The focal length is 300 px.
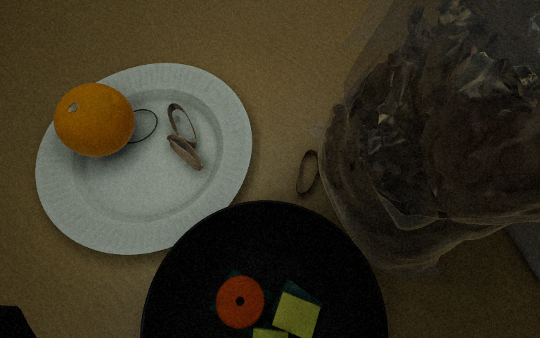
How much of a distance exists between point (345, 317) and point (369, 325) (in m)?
0.031

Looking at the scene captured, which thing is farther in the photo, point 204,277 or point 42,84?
point 42,84

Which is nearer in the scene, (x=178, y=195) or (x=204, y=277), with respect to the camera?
(x=204, y=277)

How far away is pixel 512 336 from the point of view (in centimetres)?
26.2

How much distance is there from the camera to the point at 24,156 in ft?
1.095

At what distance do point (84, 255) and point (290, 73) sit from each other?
1.006 ft

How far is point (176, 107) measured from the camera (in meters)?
0.342

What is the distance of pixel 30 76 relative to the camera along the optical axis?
379 mm

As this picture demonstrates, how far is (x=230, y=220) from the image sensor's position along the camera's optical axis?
0.251 metres

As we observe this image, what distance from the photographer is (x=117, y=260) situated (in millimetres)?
289

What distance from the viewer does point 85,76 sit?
379mm

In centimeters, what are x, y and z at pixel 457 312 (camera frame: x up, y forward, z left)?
(-13.0, 27.0, -17.1)

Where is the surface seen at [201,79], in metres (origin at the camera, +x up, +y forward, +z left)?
(0.105, 0.349, 0.081)

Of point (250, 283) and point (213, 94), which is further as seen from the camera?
point (213, 94)

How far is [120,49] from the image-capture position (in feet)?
1.303

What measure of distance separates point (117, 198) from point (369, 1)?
0.431 m

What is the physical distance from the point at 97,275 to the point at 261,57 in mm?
312
